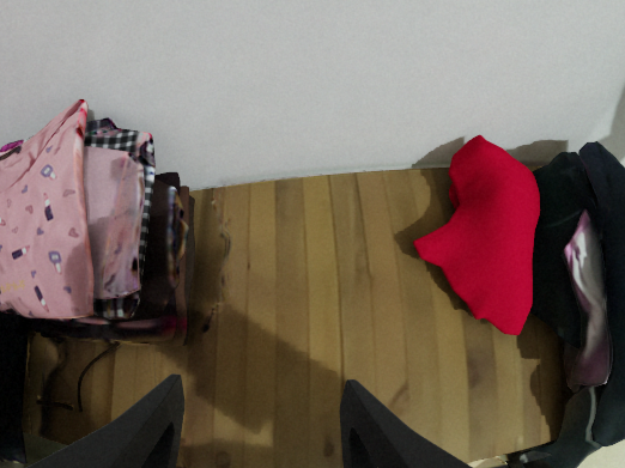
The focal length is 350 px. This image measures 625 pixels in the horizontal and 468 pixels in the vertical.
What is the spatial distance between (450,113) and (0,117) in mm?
735

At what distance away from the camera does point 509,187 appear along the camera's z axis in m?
0.441

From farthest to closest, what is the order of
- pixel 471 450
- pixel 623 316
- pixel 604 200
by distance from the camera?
pixel 604 200
pixel 471 450
pixel 623 316

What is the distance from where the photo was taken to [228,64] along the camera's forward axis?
40.2cm

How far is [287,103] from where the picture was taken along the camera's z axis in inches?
18.82

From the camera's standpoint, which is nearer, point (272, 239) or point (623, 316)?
point (623, 316)

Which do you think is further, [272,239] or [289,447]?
[272,239]

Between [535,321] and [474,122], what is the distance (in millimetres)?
332

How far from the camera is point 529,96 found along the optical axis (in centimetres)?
45.6

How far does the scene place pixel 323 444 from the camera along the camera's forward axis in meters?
0.420

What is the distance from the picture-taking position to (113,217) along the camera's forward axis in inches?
14.68

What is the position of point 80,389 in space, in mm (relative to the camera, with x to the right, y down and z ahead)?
(-395, 270, 460)

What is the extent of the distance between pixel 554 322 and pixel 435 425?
0.226 meters

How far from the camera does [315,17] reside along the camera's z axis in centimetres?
35.2

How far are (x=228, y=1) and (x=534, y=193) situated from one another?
1.594ft

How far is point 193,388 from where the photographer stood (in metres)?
0.462

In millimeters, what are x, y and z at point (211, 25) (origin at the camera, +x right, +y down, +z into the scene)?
(-109, -249, 346)

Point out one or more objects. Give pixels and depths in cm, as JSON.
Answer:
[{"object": "pink printed garment", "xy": [41, 194], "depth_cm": 31.9}, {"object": "red crumpled garment", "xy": [501, 186], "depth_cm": 44.7}]
